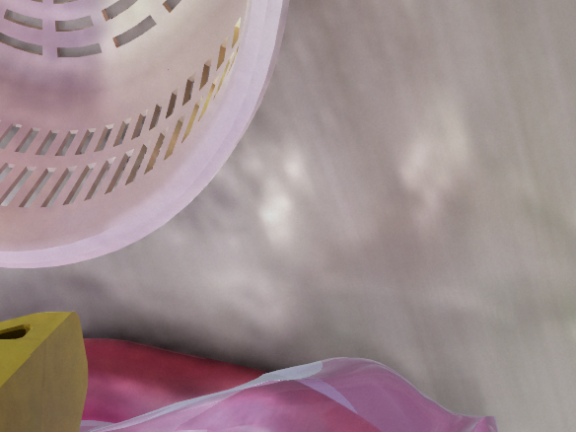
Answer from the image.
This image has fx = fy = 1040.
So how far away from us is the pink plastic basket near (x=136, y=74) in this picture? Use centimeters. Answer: 33.9 cm
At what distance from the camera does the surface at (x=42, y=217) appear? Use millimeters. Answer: 308 mm
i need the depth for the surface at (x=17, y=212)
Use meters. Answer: 0.314 m
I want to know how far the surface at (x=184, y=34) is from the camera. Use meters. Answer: 0.326 m
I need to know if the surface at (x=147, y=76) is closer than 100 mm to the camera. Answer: No
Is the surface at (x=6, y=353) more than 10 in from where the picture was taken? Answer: No
